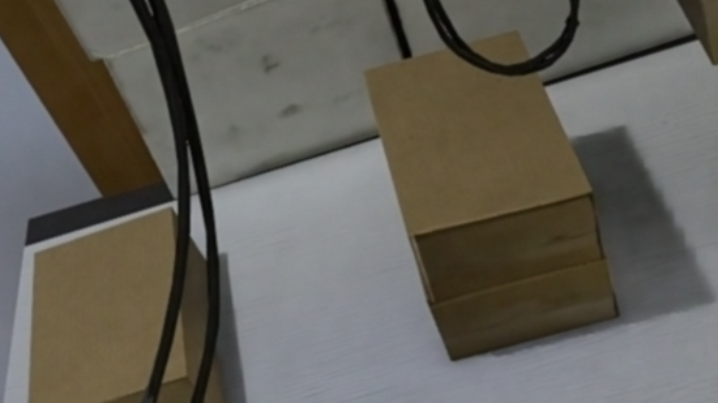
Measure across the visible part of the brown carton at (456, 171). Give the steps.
Physical span ≈ 14.3 cm
Edges: (394, 189), (568, 141)
Apparent span = √((568 − 394)² + (189 − 141)²) = 180 px
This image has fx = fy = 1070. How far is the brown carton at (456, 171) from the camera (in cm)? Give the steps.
Distance = focal length × physical span / apparent span = 1070 × 14.3 / 180 = 85.0 cm
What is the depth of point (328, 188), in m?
1.133
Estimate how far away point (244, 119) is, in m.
1.128
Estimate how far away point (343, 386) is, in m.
0.959
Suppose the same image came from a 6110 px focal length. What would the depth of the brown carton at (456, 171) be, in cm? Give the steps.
Distance = focal length × physical span / apparent span = 6110 × 14.3 / 180 = 485.4 cm
